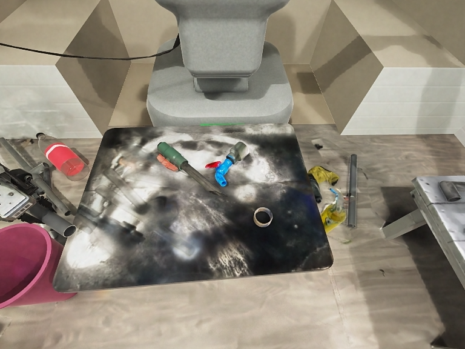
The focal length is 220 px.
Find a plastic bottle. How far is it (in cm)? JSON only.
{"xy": [57, 151], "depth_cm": 85.9}
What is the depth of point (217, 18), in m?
0.467
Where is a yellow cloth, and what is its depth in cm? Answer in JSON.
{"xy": [319, 172], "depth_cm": 91.8}
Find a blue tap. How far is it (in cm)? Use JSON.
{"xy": [238, 150], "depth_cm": 59.5}
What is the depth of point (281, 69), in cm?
91.2
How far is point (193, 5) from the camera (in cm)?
43.6
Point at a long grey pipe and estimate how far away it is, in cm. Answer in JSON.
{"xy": [353, 179], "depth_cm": 90.5}
